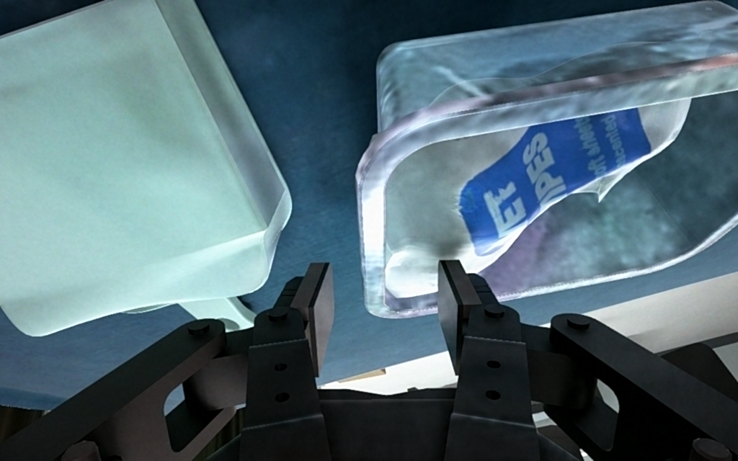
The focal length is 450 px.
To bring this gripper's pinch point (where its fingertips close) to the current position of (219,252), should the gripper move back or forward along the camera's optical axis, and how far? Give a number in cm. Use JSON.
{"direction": "forward", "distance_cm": 2.7}

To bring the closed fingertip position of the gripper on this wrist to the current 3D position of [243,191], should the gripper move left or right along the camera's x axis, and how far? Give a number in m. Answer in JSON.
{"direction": "left", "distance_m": 0.048}

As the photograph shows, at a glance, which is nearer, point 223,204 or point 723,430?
point 723,430

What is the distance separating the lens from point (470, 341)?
0.090 metres

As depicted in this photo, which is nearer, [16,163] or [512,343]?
[512,343]

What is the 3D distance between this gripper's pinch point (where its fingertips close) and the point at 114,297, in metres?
0.116

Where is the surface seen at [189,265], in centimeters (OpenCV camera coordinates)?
(-7.3, 1.4, 18.2)

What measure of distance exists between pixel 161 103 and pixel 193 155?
0.062 ft

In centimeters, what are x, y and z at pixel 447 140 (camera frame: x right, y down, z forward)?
(2.2, -2.6, 12.7)

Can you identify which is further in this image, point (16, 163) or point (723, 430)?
point (16, 163)

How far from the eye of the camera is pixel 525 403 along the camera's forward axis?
72 mm

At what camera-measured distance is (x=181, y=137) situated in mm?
134

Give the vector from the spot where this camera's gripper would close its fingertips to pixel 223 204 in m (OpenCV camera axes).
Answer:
(-0.056, -0.031, 0.002)

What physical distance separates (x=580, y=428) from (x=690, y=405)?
2.8 cm

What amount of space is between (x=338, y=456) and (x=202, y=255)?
126 millimetres

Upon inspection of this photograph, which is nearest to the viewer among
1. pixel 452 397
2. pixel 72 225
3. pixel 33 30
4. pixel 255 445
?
pixel 255 445

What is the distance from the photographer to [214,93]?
0.131m

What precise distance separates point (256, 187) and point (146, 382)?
3.24 inches

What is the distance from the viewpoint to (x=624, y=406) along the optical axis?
8.7cm

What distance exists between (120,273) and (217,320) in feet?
0.287

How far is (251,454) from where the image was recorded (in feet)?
0.198

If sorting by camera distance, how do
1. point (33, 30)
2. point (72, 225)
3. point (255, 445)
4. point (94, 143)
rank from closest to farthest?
1. point (255, 445)
2. point (33, 30)
3. point (94, 143)
4. point (72, 225)

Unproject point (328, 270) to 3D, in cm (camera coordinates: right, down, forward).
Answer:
(-1.3, 1.3, 14.8)

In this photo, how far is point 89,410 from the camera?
81 mm

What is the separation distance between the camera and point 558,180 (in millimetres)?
151

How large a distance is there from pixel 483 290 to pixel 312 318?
5.3cm

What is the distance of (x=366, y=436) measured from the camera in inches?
2.94
